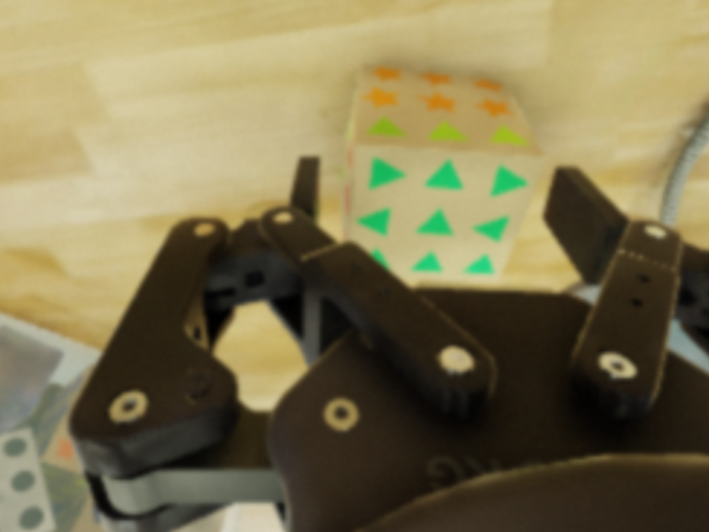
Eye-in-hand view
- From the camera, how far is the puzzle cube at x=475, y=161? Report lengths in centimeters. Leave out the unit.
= 13.3
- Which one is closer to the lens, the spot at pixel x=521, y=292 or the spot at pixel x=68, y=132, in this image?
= spot at pixel x=521, y=292
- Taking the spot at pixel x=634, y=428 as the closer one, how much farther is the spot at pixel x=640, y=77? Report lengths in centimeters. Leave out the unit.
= 9.3
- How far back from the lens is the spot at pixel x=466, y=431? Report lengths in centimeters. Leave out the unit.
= 7.6
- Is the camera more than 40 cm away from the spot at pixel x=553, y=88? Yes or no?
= No
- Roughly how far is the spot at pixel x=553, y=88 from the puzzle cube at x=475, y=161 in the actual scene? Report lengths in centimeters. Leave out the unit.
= 7.1
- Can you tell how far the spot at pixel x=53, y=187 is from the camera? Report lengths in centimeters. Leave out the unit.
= 21.1
